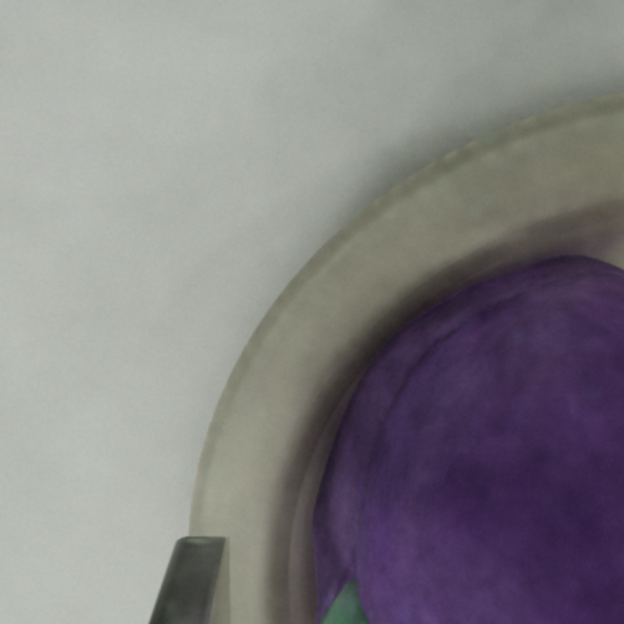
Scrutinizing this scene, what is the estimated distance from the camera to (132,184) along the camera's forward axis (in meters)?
0.218

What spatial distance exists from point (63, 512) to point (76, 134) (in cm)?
7.8

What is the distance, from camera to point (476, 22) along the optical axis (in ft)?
0.637

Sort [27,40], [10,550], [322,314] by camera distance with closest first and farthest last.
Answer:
[322,314] → [27,40] → [10,550]

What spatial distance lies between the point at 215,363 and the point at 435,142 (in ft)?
0.192

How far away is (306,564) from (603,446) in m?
0.068

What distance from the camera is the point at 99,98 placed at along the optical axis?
21.6 cm

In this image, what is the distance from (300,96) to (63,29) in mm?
46

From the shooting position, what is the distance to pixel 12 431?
0.238 m

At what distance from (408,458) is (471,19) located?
0.258ft

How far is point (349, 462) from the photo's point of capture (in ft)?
0.578

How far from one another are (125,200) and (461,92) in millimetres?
65

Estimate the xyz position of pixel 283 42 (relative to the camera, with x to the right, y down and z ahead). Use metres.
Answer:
(-0.005, -0.046, 0.204)

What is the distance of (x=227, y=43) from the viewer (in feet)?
0.679

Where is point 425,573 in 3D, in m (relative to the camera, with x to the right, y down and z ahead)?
(0.014, 0.033, 0.147)

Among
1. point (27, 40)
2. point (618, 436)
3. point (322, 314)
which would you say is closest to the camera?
point (618, 436)

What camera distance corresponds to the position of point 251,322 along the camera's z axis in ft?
0.713

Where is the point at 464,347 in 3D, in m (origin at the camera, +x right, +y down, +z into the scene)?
(0.020, 0.005, 0.154)

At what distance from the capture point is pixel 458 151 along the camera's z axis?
165 mm

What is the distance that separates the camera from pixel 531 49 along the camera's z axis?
0.632 feet

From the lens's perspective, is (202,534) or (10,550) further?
(10,550)

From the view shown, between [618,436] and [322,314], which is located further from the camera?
[322,314]
